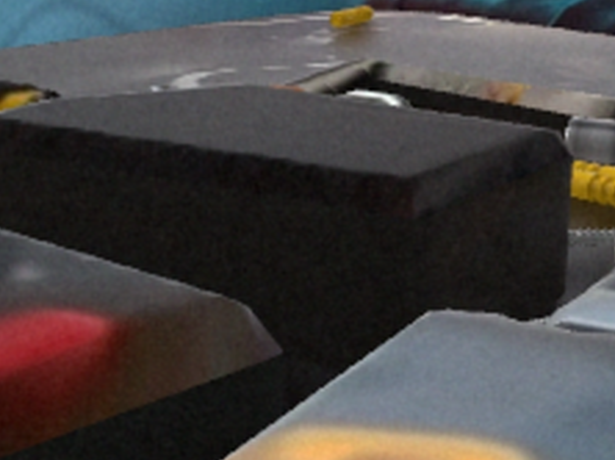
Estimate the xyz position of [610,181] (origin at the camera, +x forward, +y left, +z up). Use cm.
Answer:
(29.3, -5.7, 0.9)

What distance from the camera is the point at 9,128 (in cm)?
22.8

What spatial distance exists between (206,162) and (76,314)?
8.7 cm

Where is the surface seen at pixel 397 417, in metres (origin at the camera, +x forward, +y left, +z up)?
(0.118, -0.007, -0.014)

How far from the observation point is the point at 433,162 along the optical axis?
0.684 feet

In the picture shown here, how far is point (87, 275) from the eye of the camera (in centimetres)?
13.7

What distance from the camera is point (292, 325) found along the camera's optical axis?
20.8 cm

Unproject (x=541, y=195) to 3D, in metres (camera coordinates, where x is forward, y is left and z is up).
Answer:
(0.225, -0.034, 0.005)

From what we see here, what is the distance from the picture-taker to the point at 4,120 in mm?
230

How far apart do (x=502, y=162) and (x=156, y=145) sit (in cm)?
4.8

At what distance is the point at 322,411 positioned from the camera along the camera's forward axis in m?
0.119

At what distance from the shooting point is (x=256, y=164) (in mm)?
208

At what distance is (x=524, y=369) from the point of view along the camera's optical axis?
0.128m

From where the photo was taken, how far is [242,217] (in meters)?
0.208

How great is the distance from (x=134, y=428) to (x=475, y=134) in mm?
115

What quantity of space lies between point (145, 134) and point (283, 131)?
20mm
